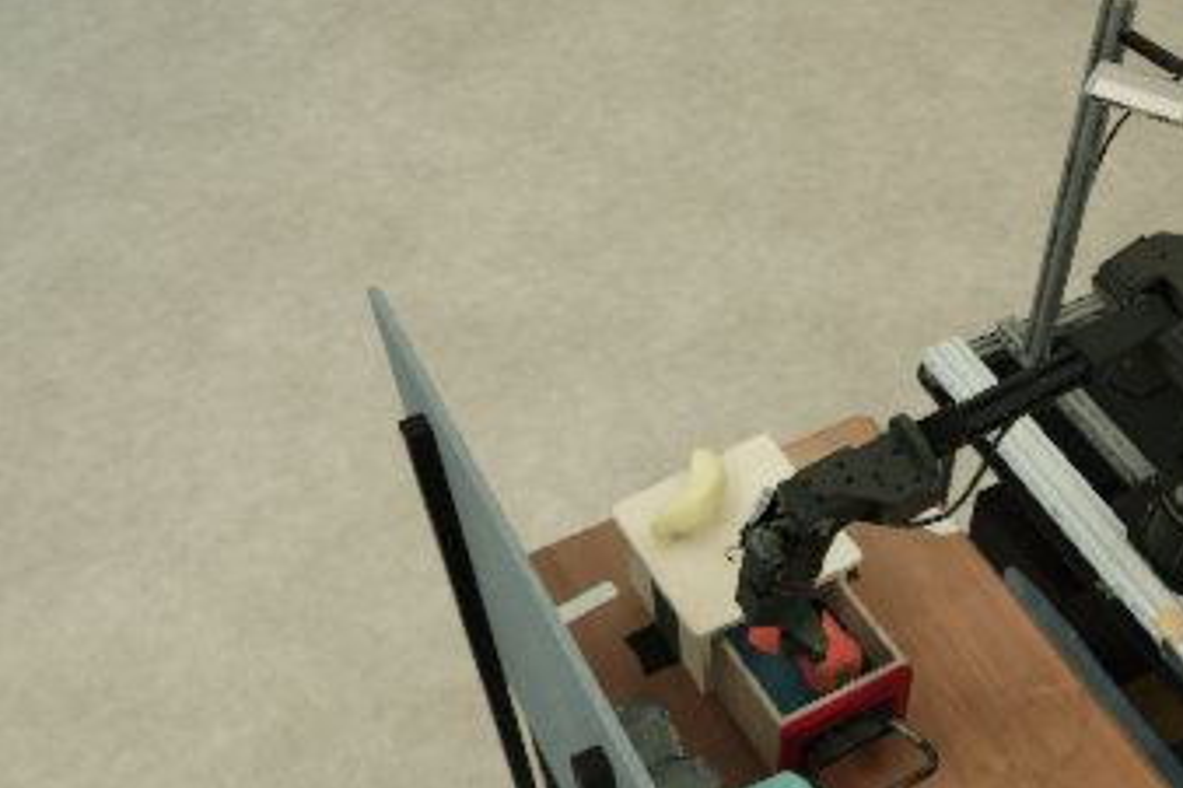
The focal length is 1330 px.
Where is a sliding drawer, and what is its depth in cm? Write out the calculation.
Location: (855, 730)
Opposite edges: (754, 745), (906, 658)
Span in the image = √((906 - 754)² + (745 - 658)²) = 175 px
Actual span ≈ 13.6 cm
Depth = focal length × actual span / span in the image = 1330 × 13.6 / 175 = 103.4 cm
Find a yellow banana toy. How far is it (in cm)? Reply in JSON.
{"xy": [708, 499], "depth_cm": 104.2}
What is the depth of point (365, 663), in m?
1.913
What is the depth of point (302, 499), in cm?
209.7
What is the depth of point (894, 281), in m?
2.312
